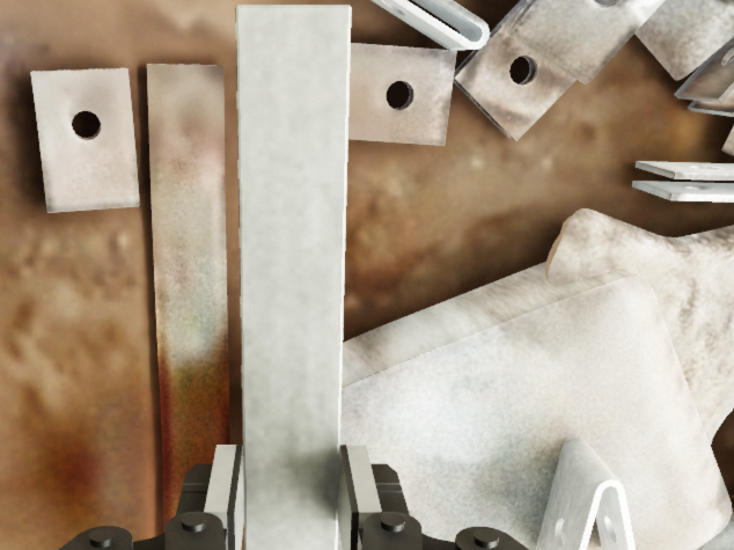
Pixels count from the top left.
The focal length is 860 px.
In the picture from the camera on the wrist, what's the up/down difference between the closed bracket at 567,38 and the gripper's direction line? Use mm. 108 up
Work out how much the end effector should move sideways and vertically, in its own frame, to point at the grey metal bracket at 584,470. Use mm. 87 right, 12 down
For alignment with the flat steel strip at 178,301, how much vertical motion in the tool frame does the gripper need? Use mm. 25 up
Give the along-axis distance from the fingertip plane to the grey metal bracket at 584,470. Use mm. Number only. 34
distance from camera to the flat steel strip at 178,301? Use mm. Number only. 292
